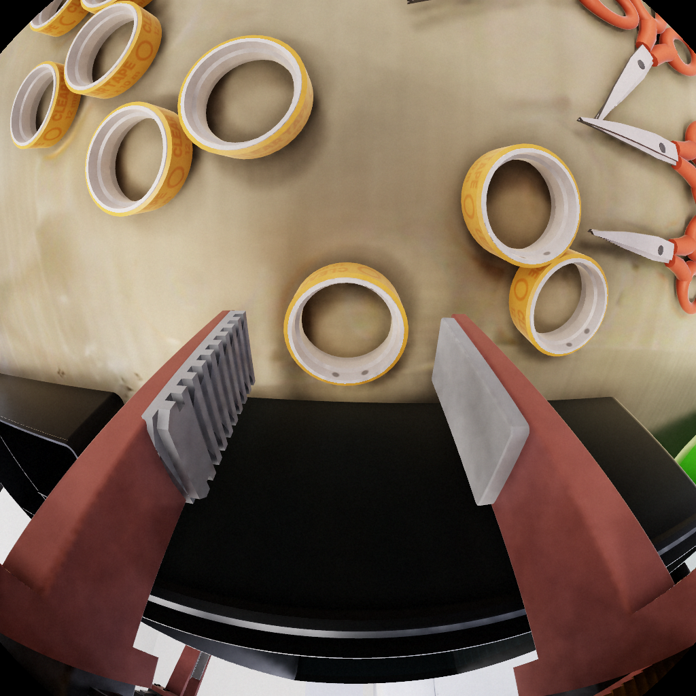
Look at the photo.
The distance from the tape roll at column 302, row 351 to the orange scissors at column 632, row 134 is thirteen centimetres.
Comparing the orange scissors at column 632, row 134 with pixel column 28, row 420, the nearer to the camera is the orange scissors at column 632, row 134.
The estimated distance from pixel column 325, row 68 to pixel column 283, row 187 is four centimetres.
From where the picture was taken, the tape roll at column 302, row 351 is about nine centimetres away.
